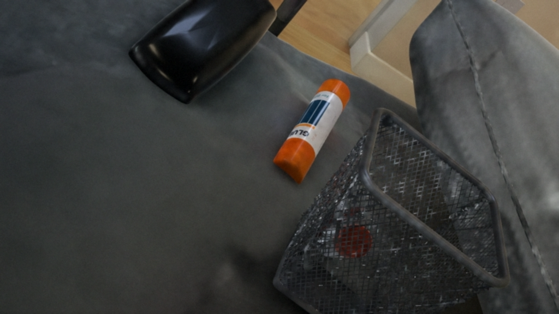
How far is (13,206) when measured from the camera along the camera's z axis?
0.939 ft

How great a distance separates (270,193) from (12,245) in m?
0.170

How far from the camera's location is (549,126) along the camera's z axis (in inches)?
16.02

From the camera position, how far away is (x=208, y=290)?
32.5 centimetres

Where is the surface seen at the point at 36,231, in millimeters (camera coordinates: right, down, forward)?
(-121, 37, 287)

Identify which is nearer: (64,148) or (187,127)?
(64,148)

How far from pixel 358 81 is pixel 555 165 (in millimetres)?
269

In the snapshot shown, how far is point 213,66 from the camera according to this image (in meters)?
0.425

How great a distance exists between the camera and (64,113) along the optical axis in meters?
0.340

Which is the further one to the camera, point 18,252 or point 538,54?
point 538,54

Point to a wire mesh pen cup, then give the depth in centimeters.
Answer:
(292, 269), 32.9 centimeters

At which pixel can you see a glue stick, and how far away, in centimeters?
[315,119], 44.6 centimeters

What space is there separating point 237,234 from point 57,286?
0.119 m

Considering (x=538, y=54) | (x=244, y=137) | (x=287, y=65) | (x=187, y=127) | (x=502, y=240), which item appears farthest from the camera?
(x=287, y=65)

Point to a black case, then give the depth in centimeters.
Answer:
(181, 52), 41.5 centimeters

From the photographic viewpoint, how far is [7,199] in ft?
0.938

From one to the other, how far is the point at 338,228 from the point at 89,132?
0.157 metres

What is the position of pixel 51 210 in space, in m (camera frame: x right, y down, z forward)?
(-0.117, 0.027, 0.297)

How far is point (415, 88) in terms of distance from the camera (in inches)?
21.35

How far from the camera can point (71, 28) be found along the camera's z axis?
1.296 feet
